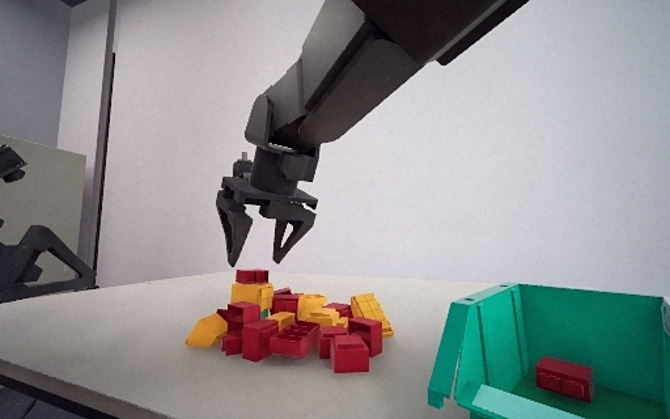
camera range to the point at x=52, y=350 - 0.309 m
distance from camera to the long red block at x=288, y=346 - 0.269 m
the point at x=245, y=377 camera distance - 0.247 m
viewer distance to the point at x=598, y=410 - 0.195 m
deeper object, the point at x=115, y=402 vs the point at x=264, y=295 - The point at x=264, y=295
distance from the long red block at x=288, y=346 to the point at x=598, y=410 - 0.238 m
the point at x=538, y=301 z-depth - 0.262 m
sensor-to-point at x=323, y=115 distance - 0.242 m
